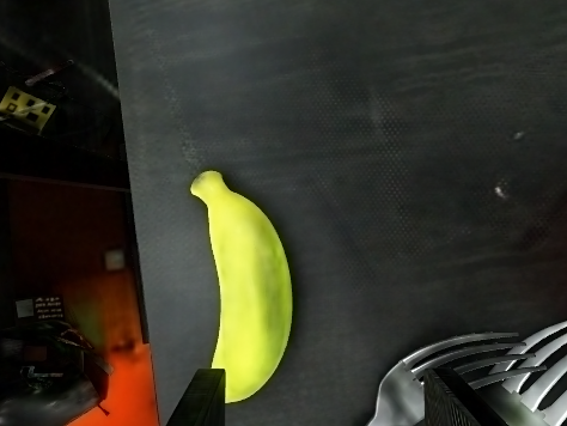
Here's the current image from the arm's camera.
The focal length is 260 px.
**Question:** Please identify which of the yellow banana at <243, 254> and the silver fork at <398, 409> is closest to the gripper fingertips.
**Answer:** the yellow banana

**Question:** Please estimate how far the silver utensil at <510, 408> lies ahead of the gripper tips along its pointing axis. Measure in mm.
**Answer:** 41 mm

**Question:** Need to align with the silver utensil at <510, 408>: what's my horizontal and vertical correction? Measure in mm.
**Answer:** right by 82 mm, then down by 33 mm

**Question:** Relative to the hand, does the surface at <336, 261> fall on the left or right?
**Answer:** right

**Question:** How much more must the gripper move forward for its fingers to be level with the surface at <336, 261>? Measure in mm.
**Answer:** 57 mm

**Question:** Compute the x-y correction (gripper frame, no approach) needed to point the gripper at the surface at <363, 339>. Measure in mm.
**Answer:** right by 26 mm, then down by 13 mm

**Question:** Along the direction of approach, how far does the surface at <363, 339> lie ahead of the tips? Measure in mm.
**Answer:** 56 mm

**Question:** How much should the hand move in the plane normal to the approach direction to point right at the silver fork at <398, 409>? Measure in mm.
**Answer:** right by 40 mm, then down by 42 mm

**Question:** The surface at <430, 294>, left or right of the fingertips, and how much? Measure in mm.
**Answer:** right by 58 mm

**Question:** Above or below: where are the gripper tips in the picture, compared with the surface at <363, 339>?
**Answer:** below

